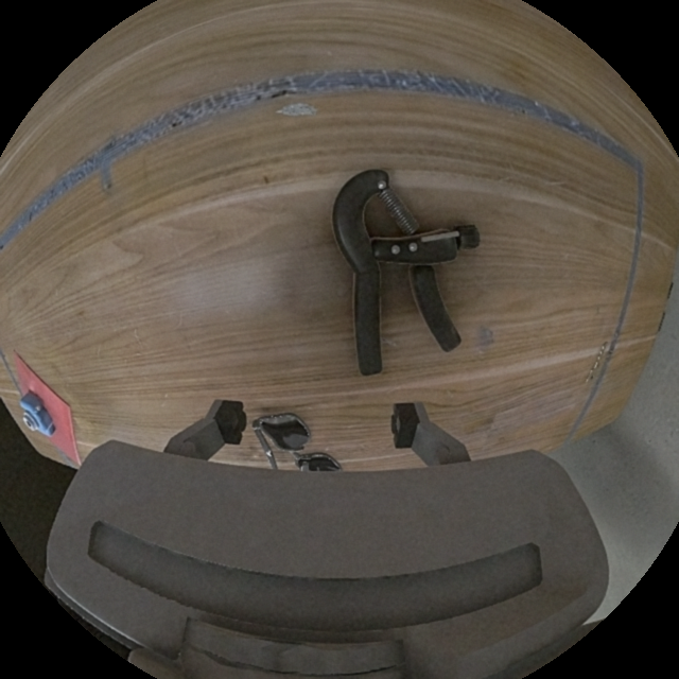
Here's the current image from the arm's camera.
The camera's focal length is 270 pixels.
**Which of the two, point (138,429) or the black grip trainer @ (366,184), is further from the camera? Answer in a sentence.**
The more distant is point (138,429).

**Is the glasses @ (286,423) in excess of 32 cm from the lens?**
No.

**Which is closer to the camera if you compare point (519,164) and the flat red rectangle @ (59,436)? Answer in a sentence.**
Point (519,164) is nearer.

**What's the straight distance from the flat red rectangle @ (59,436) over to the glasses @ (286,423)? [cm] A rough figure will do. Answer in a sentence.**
It's about 49 cm.

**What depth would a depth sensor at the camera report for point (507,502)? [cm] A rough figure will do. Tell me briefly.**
Approximately 6 cm.

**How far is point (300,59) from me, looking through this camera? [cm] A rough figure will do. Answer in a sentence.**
Its depth is about 11 cm.

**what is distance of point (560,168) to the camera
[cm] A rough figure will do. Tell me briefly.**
Depth: 14 cm.

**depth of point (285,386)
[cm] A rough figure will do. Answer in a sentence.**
It's about 24 cm away.

